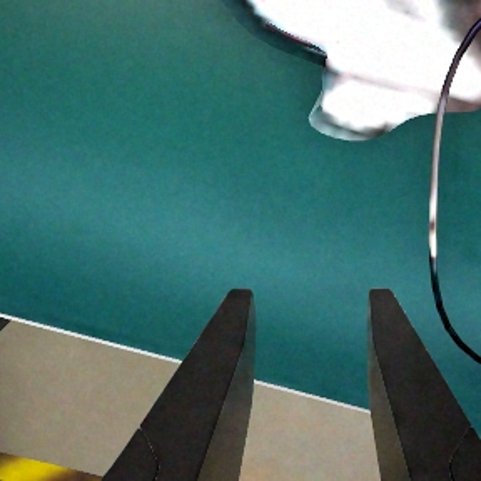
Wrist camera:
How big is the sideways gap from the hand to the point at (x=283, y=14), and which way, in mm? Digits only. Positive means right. -9
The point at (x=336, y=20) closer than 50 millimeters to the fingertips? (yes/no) No.
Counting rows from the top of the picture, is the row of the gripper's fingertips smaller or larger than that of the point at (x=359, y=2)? Larger.
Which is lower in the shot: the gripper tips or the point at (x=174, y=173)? The gripper tips.
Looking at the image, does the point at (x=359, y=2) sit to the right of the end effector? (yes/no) Yes.
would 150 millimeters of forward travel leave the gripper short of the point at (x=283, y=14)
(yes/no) No.
